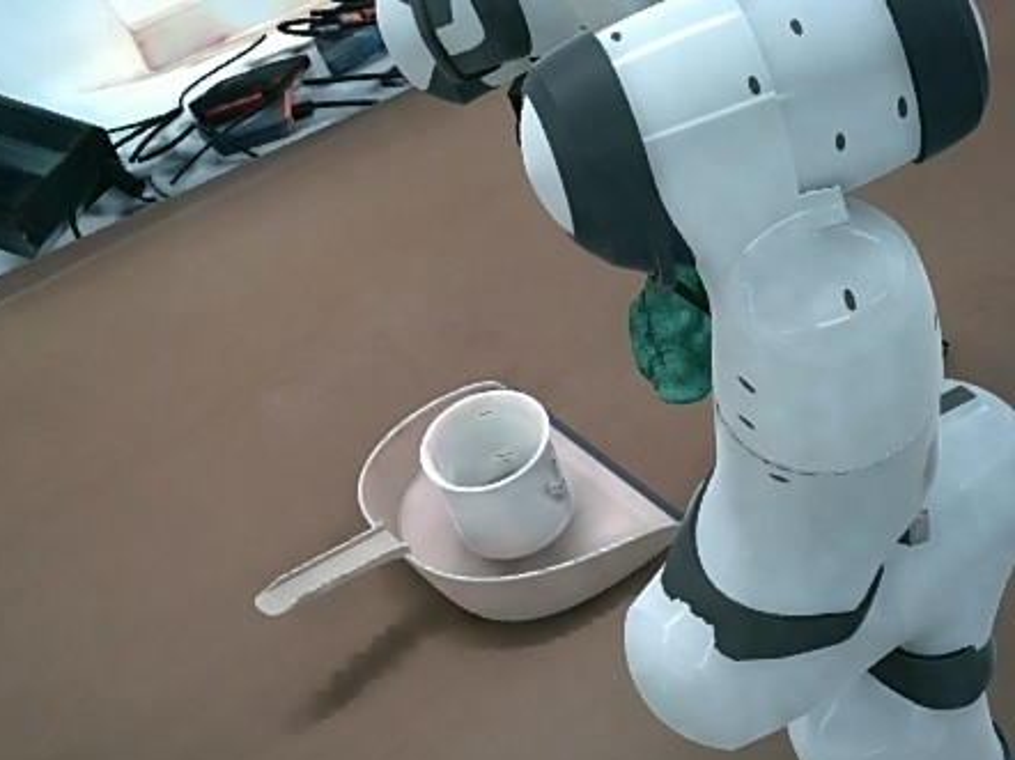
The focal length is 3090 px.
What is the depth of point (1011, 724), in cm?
199.0
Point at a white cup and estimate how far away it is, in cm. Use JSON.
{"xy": [531, 490], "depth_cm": 217.6}
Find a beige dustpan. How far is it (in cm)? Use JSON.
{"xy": [630, 515], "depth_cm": 221.1}
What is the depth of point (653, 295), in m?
2.075
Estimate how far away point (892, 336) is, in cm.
139.3
